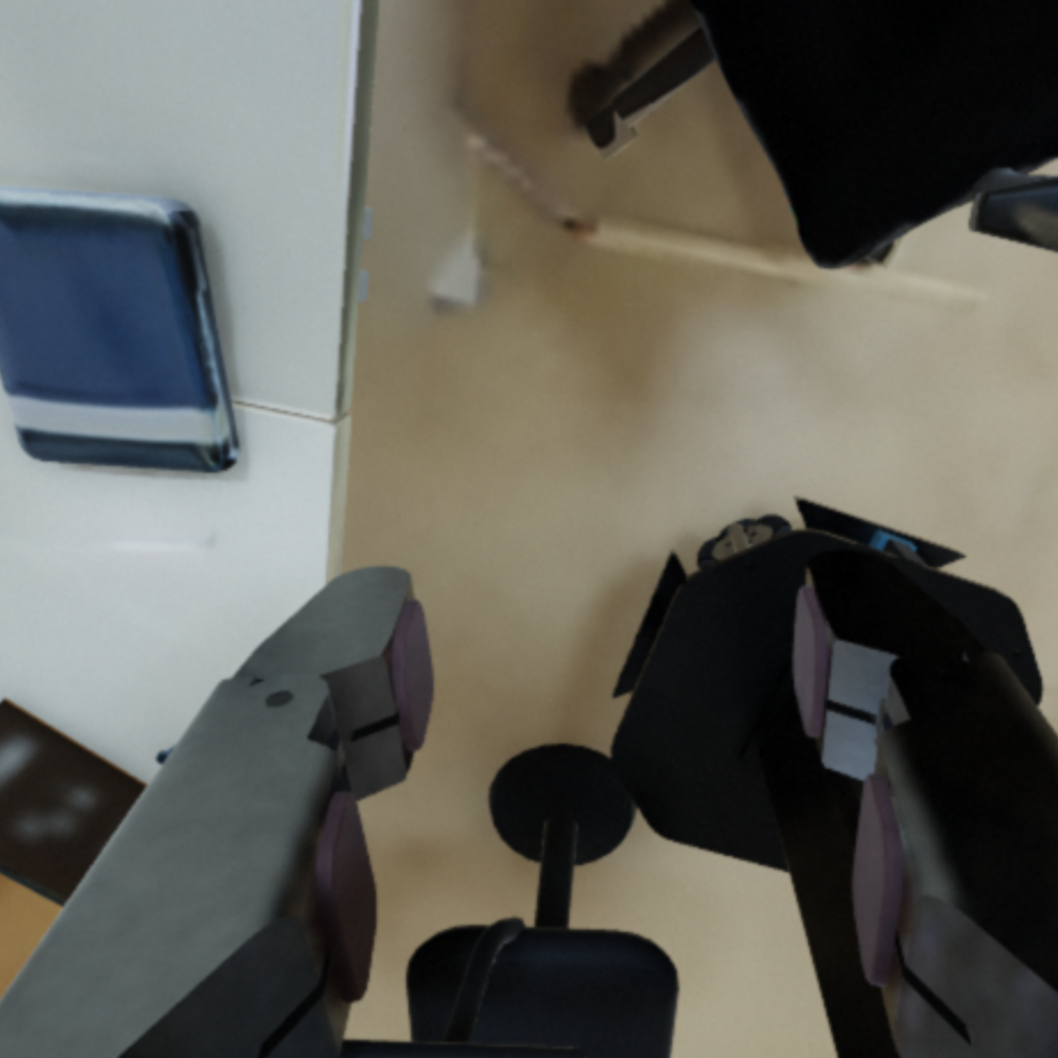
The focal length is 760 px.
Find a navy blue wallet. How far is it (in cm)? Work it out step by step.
Position in the image: (60, 327)
Edges: (67, 190), (114, 465)
Apparent size = √((114 − 67)² + (465 − 190)²) = 279 px
True size ≈ 11.7 cm
Distance = focal length × true size ÷ apparent size = 760 × 11.7 ÷ 279 = 31.9 cm
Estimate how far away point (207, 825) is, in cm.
11.1
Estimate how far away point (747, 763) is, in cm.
104.1
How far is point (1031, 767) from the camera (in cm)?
11.6
